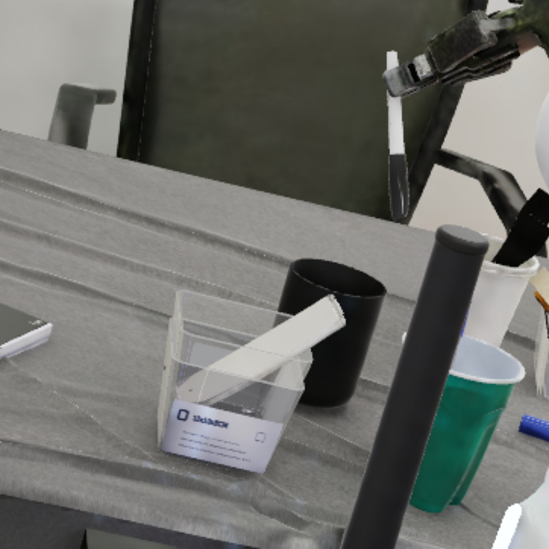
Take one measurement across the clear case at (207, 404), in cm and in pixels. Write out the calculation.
Physical size ≈ 9.8 cm
Edge pixels: (162, 383), (279, 439)
Size in the image = sqrt((279 - 162)^2 + (439 - 383)^2) = 130 px
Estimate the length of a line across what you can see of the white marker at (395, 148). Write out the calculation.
Physical size ≈ 9.9 cm
Edge pixels: (393, 97), (400, 218)
Size in the image = sqrt((400 - 393)^2 + (218 - 97)^2) = 121 px
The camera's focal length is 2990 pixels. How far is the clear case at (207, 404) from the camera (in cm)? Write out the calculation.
Depth = focal length * physical size / size in the image = 2990 * 9.8 / 130 = 225.4 cm
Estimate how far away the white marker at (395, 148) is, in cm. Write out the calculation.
Depth = focal length * physical size / size in the image = 2990 * 9.9 / 121 = 244.6 cm
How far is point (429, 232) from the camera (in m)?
3.042
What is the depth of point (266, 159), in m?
3.699
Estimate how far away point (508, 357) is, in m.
2.315
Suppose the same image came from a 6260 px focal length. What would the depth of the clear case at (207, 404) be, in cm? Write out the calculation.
Depth = focal length * physical size / size in the image = 6260 * 9.8 / 130 = 471.9 cm
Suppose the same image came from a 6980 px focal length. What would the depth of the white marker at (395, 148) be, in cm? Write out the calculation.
Depth = focal length * physical size / size in the image = 6980 * 9.9 / 121 = 571.1 cm
